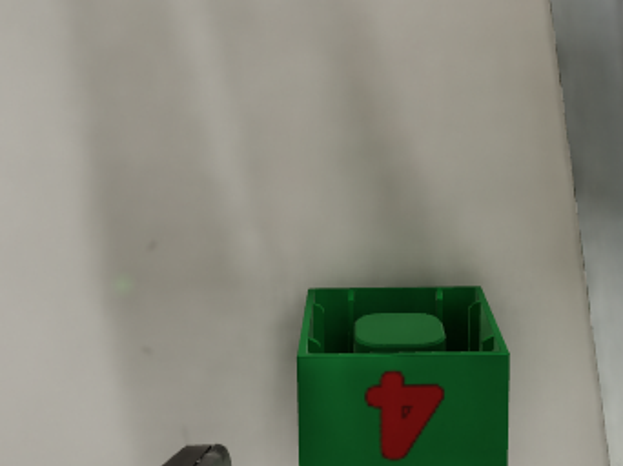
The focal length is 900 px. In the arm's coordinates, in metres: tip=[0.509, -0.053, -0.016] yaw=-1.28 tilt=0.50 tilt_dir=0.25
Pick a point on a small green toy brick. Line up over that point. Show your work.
Small green toy brick: at (443, 383)
Spot straight below the gripper: (418, 408)
Offset right in the image ≈ 0.004 m
Offset up in the image ≈ 0.004 m
Image right, in the arm's axes = (cos(yaw), sin(yaw)) = (cos(-1.28), sin(-1.28)) = (0.287, -0.958)
Image up, in the arm's axes = (-sin(yaw), cos(yaw)) = (0.958, 0.287)
Move = offset right × image right + offset up × image up = 0.004 × (0.287, -0.958) + 0.004 × (0.958, 0.287) = (0.005, -0.003) m
Target = tip + move = (0.509, -0.053) + (0.005, -0.003) = (0.514, -0.056) m
Length of the move = √(0.005² + (-0.003)²) = 0.006 m
Already lined up (within 0.02 m)? 0.006 < 0.02, so yes
